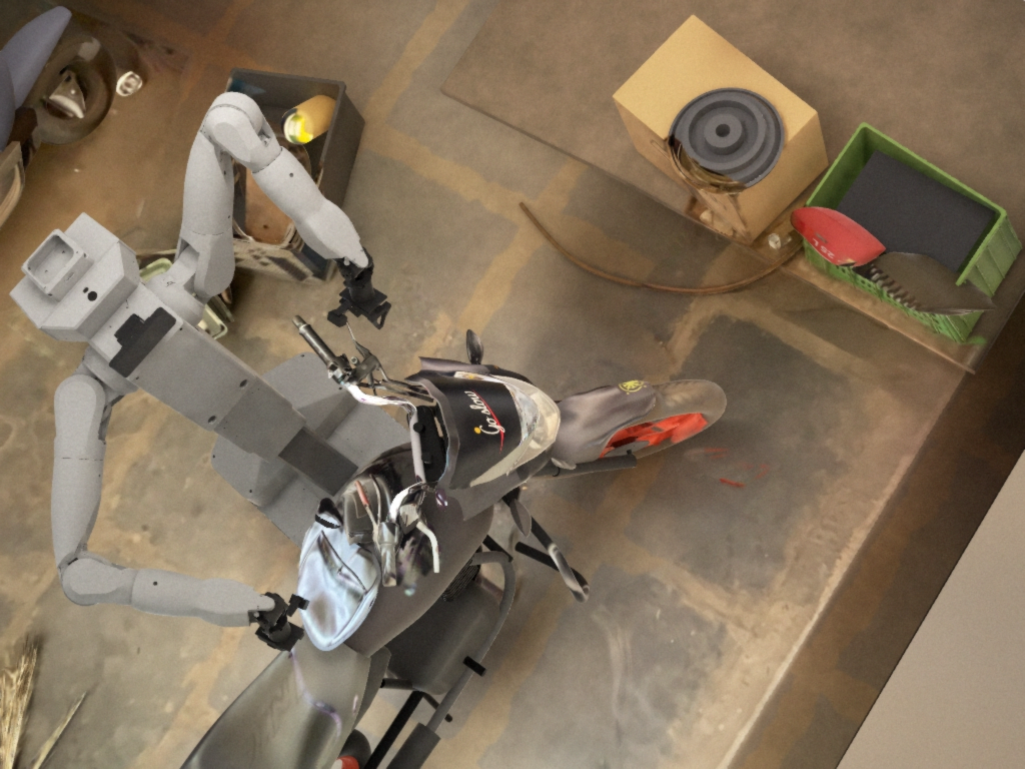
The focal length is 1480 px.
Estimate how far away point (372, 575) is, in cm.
371.5
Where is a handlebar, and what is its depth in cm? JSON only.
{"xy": [409, 501], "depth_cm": 362.0}
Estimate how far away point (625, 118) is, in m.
4.727
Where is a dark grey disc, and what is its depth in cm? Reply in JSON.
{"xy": [703, 155], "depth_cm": 443.6}
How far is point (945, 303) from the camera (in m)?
4.187
